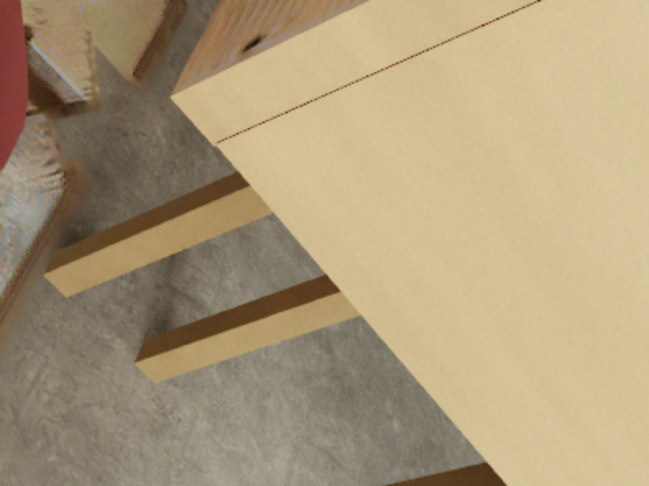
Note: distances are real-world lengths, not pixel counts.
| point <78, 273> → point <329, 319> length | 0.32 m |
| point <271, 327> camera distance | 1.27 m |
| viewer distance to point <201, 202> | 1.16 m |
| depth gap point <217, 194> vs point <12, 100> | 1.02 m |
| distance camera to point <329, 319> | 1.24 m |
